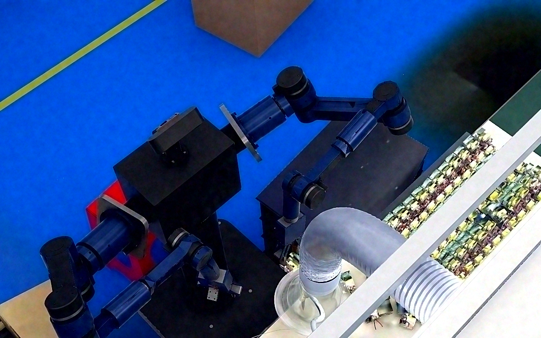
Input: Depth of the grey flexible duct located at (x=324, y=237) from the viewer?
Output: About 1.49 meters.
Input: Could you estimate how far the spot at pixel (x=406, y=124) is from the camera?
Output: About 2.02 meters.
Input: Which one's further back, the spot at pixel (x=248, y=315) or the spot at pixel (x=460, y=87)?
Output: The spot at pixel (x=460, y=87).
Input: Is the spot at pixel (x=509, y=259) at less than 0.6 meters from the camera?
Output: No.
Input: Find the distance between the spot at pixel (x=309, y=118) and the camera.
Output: About 2.15 meters.
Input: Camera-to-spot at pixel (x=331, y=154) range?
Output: About 1.91 meters.
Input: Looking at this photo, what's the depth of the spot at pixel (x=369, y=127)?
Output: About 1.93 meters.
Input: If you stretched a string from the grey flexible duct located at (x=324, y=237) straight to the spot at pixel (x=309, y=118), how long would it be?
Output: About 0.72 meters.
